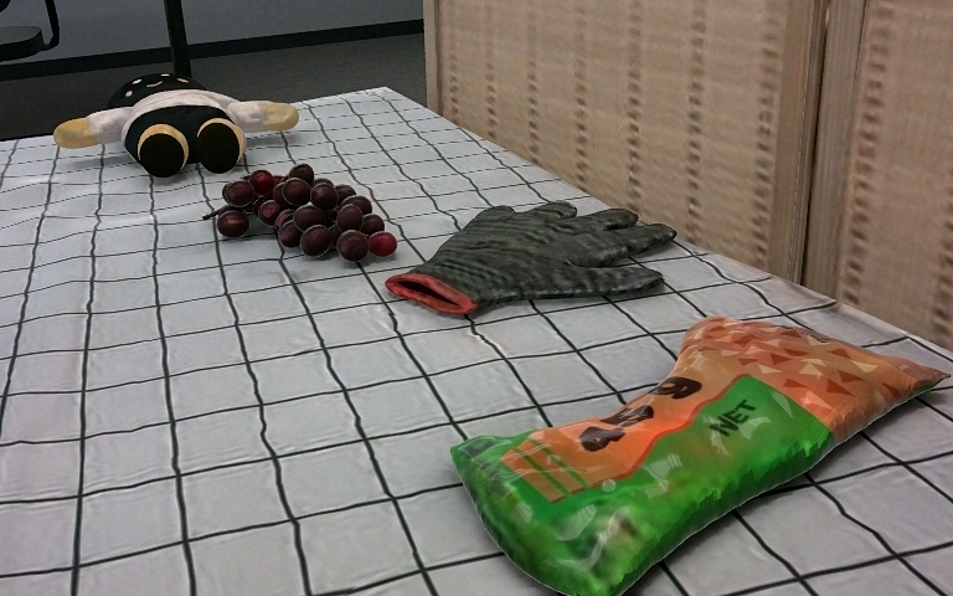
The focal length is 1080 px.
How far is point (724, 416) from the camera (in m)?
0.394
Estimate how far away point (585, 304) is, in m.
0.563
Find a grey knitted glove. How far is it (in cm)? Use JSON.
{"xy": [531, 261], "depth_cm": 58.9}
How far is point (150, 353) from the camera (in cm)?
53.3
